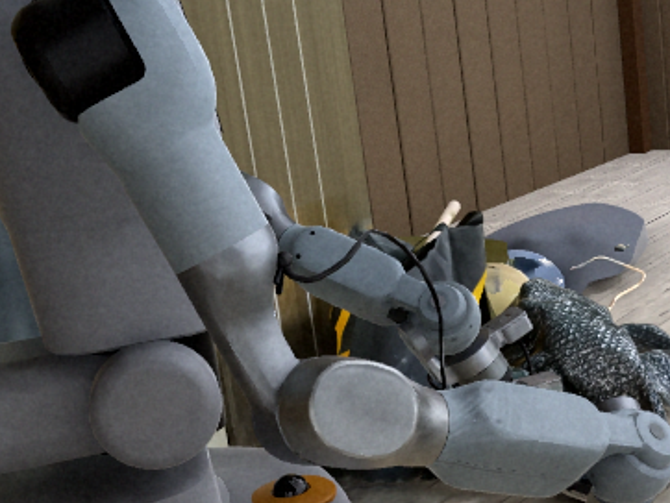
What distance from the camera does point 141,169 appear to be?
92.5 cm

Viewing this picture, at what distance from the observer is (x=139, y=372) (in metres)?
1.095

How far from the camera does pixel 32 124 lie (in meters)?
1.041

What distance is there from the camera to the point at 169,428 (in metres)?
1.109

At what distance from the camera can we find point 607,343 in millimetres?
1814

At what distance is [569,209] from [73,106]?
95.20 inches

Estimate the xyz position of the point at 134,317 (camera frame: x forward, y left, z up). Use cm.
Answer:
(112.1, 18.9, -6.3)

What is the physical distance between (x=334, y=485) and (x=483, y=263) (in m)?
0.807

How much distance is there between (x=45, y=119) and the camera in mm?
1039

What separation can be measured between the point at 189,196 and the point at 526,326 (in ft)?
2.280

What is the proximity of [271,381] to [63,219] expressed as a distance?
0.870ft

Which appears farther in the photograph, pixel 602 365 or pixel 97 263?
pixel 602 365

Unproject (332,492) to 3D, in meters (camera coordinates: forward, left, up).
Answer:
(1.259, 0.003, -0.266)

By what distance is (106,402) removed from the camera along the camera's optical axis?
1.096m

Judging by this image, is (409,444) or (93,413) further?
(93,413)

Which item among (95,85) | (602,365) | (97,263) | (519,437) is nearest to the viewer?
(95,85)

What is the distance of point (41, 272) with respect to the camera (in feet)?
3.630

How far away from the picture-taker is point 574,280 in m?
2.875

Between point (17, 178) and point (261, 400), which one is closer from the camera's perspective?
point (261, 400)

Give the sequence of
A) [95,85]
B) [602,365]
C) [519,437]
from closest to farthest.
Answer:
[95,85], [519,437], [602,365]

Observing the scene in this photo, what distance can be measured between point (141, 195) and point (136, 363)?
0.223 meters

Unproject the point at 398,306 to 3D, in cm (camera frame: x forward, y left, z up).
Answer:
(147.9, -8.3, -7.1)

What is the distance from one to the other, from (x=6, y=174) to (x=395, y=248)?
114.0 cm
